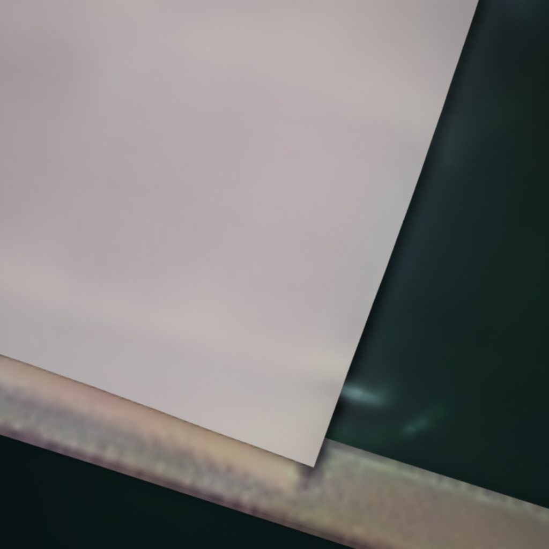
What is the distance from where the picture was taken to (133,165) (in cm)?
37.5

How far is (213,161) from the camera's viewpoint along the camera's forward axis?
1.232 feet

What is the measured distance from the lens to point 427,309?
37.5 centimetres

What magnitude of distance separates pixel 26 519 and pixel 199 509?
2.87 inches

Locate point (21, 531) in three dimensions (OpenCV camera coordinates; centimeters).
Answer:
(-10.6, 10.8, 36.5)

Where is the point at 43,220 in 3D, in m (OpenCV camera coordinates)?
(-0.099, -0.023, 0.373)

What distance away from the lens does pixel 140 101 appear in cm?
37.9

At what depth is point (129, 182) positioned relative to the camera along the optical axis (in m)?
0.375

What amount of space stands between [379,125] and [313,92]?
3.2 centimetres

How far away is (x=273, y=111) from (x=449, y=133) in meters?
0.078

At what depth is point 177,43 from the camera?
382 millimetres

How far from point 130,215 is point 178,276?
0.034 meters

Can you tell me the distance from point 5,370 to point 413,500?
0.587ft

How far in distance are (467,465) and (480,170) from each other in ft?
0.416

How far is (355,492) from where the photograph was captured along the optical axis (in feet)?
1.188

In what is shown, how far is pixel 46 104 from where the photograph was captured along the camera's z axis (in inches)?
14.91

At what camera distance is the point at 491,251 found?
0.378 metres

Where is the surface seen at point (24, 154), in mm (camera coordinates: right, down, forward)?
(-108, -52, 376)
